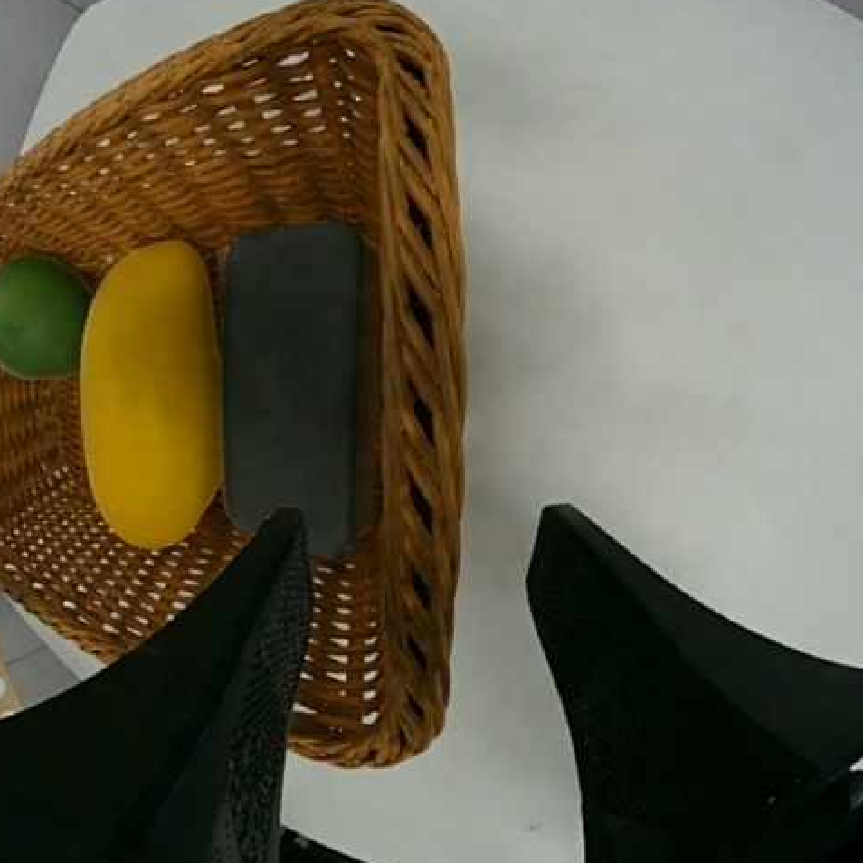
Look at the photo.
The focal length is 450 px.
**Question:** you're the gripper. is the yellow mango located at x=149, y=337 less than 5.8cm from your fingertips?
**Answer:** no

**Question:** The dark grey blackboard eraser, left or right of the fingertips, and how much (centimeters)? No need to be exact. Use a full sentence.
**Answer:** The arm's lateral step to align the jaws with the dark grey blackboard eraser is 4cm left.

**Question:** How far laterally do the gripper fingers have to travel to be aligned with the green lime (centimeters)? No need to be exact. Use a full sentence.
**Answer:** To line the gripper up with the green lime, it needs to move 16cm left.

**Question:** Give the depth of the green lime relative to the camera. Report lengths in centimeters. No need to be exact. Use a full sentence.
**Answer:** The z-distance from the camera to the green lime is 16cm.

